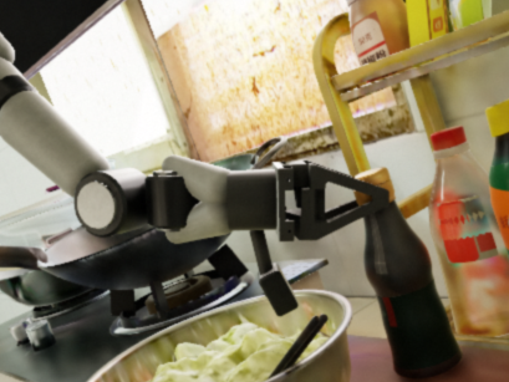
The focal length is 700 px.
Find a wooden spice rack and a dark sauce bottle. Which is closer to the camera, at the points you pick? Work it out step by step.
Wooden spice rack: at (349, 91), depth: about 71.5 cm
Dark sauce bottle: at (410, 305), depth: about 64.4 cm
Depths: 64.4 < 71.5
Closer: dark sauce bottle
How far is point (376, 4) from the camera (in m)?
0.667
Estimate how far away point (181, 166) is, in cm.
66.3
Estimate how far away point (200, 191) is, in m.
0.646
